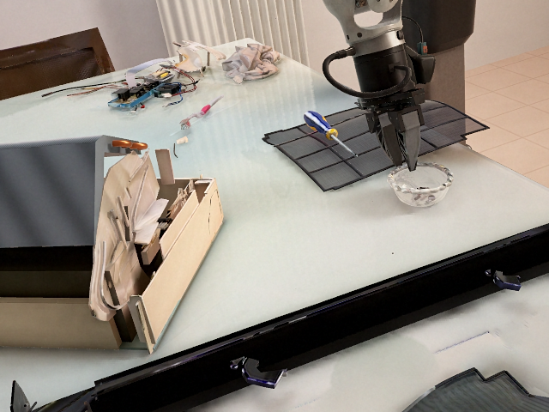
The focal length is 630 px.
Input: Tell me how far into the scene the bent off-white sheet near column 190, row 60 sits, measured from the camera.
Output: 60.1 in
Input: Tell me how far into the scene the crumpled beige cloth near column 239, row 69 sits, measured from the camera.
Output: 59.4 in
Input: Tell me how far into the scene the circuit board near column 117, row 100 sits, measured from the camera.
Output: 56.7 in
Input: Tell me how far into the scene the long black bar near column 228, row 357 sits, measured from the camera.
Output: 24.8 in
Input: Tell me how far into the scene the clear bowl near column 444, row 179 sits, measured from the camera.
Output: 34.7 in
